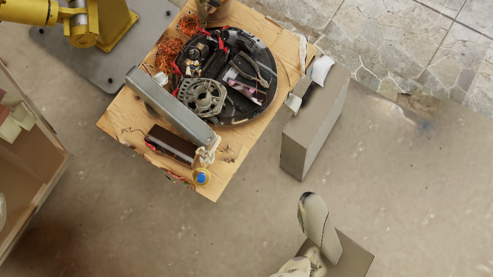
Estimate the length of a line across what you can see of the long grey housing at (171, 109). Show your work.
True size ≈ 34.0 cm
Endpoints: (127, 72), (212, 143)
Size in pixels = sqrt((212 - 127)^2 + (143 - 72)^2) = 111 px
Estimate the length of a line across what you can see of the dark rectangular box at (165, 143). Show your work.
True size ≈ 20.3 cm
Endpoints: (138, 129), (195, 160)
Size in pixels = sqrt((195 - 138)^2 + (160 - 129)^2) = 65 px
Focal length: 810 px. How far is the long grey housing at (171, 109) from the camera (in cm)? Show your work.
Distance from the camera = focal length * true size / size in pixels = 810 * 34.0 / 111 = 248.1 cm
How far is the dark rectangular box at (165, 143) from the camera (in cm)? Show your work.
Distance from the camera = focal length * true size / size in pixels = 810 * 20.3 / 65 = 253.0 cm
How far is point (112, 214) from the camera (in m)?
2.934
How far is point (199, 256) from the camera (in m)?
2.869
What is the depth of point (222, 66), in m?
2.603
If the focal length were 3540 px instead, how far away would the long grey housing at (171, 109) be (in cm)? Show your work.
Distance from the camera = focal length * true size / size in pixels = 3540 * 34.0 / 111 = 1084.3 cm
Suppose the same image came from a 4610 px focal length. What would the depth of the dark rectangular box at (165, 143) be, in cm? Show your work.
Distance from the camera = focal length * true size / size in pixels = 4610 * 20.3 / 65 = 1439.7 cm
